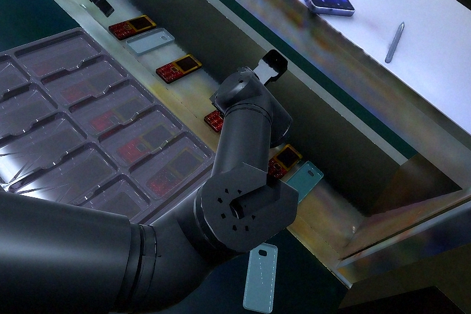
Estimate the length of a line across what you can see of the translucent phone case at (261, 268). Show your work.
Actual span ≈ 14.1 cm
Edges: (257, 311), (265, 243)
Apparent span = √((265 − 257)² + (311 − 243)²) = 68 px
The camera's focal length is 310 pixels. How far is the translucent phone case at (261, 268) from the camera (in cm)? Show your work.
Depth = focal length × actual span ÷ apparent span = 310 × 14.1 ÷ 68 = 64.3 cm
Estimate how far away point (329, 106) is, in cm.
101.4
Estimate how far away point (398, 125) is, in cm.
49.0
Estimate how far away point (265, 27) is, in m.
1.145
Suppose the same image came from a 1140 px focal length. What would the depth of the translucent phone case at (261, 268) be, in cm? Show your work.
Depth = focal length × actual span ÷ apparent span = 1140 × 14.1 ÷ 68 = 236.4 cm
